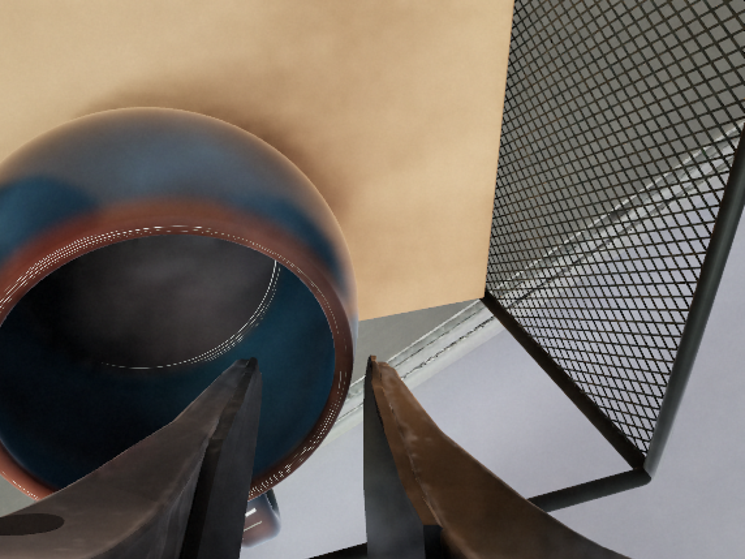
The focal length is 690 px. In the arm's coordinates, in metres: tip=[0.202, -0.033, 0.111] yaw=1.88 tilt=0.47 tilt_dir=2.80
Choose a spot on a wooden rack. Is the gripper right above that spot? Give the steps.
Wooden rack: pixel (373, 132)
Going straight down, the gripper lands at: (261, 232)
Offset right in the picture ≈ 0.032 m
Offset up in the picture ≈ 0.023 m
Picture right, in the arm's axes = (cos(yaw), sin(yaw)) = (cos(1.88), sin(1.88)) = (-0.304, 0.953)
Picture up, in the arm's axes = (-sin(yaw), cos(yaw)) = (-0.953, -0.304)
Move = offset right * picture right + offset up * picture up = 0.032 * (-0.304, 0.953) + 0.023 * (-0.953, -0.304) = (-0.032, 0.024) m
New position = tip + move = (0.202, -0.033) + (-0.032, 0.024) = (0.170, -0.009) m
Distance to move = sqrt((-0.032)^2 + 0.024^2) = 0.040 m
Lined up (within 0.02 m)? 0.040 >= 0.02, so no
